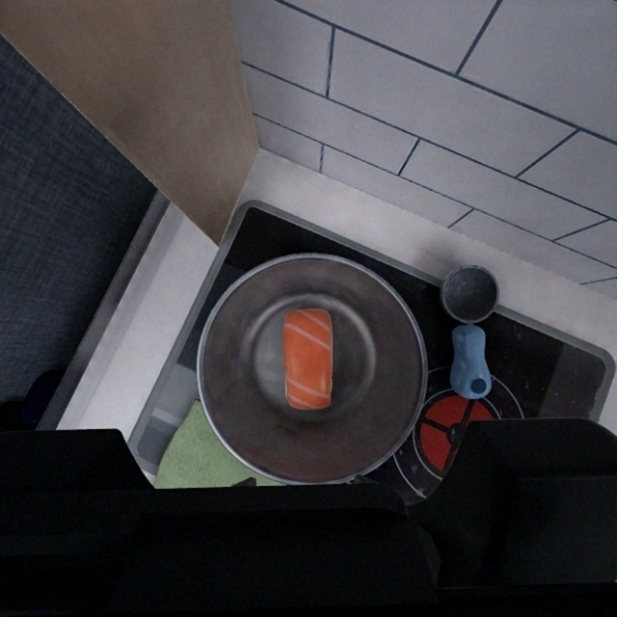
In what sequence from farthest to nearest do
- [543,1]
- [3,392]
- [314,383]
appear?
[3,392] > [314,383] > [543,1]

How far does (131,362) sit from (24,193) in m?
0.131

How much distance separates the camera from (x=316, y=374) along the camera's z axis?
18.6 centimetres

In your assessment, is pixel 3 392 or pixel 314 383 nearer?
pixel 314 383

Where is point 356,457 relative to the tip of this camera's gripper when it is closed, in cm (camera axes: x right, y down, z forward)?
(2.7, 0.2, 3.1)

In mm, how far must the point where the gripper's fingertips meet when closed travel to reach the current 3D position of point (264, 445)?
47

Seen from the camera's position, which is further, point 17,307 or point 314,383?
point 17,307

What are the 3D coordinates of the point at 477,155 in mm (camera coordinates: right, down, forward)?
(80, -72, 153)

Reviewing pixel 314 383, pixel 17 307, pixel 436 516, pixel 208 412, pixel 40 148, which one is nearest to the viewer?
pixel 436 516

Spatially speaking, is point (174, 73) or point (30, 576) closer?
point (30, 576)

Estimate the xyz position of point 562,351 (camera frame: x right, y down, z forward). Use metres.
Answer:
(0.171, 0.029, 0.219)

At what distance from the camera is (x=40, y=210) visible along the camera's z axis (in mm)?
230

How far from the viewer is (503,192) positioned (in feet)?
0.557

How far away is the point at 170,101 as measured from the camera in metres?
0.122

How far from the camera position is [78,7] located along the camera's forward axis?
0.079 m

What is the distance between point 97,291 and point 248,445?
0.814 feet

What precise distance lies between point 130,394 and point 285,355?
0.114m

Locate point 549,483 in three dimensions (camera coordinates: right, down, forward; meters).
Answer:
(0.029, 0.021, 0.040)

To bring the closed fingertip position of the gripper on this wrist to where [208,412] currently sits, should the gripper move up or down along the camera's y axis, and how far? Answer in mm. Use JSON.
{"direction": "up", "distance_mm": 26}

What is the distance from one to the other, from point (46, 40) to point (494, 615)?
5.09 inches

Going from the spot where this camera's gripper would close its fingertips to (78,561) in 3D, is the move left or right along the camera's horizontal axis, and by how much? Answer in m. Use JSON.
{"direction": "left", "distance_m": 0.025}

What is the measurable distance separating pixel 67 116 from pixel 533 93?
27.0cm

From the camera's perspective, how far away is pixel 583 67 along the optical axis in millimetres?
100

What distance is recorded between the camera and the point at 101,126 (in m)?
0.099

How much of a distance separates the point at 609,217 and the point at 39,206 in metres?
0.341

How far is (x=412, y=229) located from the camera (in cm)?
22.9

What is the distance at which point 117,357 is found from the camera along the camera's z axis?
0.723 ft
